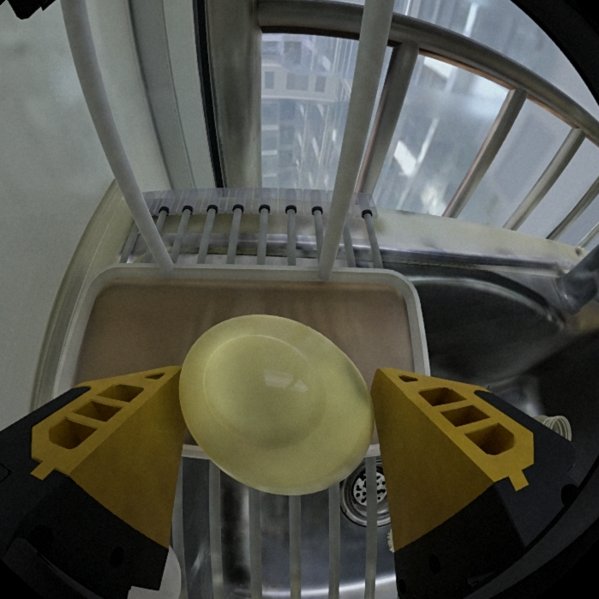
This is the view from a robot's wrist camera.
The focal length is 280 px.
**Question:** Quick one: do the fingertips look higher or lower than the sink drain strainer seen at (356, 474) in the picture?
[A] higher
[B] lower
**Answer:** [A]

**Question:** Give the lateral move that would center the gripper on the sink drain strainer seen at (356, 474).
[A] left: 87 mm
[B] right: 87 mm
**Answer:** [B]

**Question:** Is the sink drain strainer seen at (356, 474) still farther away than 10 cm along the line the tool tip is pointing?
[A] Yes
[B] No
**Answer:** [B]

